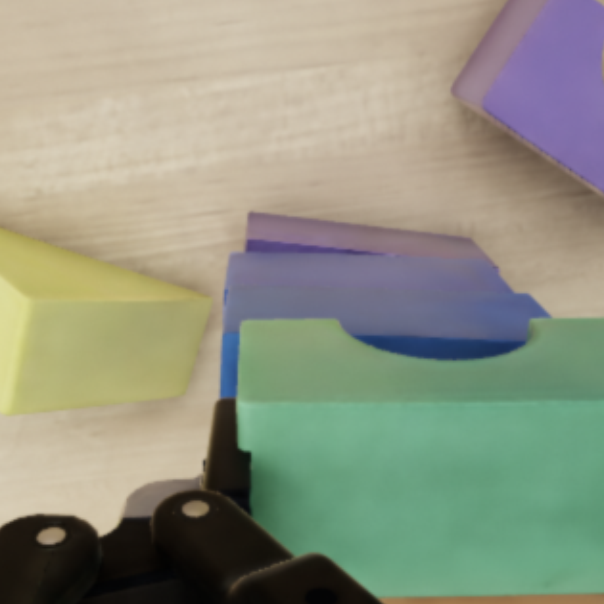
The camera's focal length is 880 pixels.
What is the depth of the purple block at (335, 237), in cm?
28.1
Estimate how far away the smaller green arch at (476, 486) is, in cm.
15.2
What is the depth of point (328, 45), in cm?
26.5
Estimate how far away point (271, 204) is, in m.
0.284
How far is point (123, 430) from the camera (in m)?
0.317
